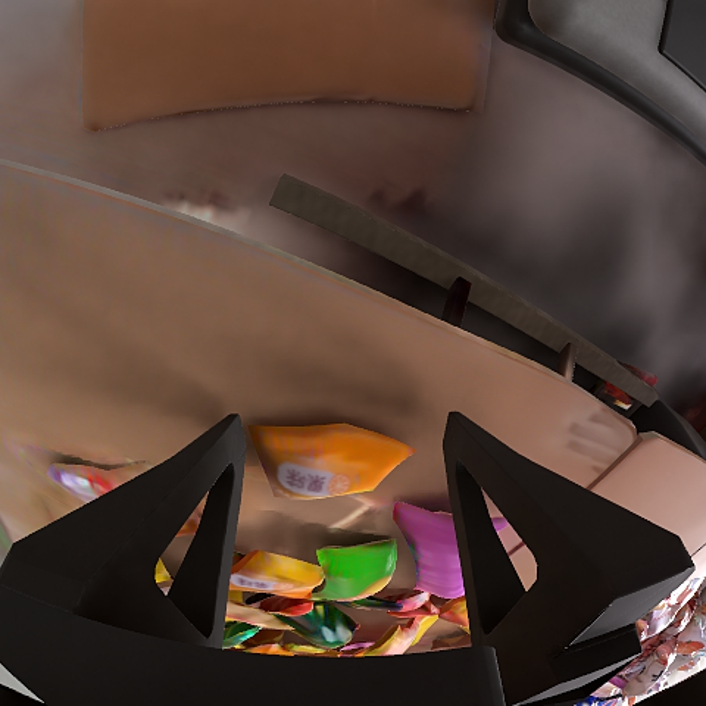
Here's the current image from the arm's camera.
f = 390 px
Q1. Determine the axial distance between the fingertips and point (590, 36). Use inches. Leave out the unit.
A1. 11.1

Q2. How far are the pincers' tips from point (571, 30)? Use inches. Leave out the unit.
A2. 17.0

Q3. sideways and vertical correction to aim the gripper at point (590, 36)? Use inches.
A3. 9.8 right and 8.9 up

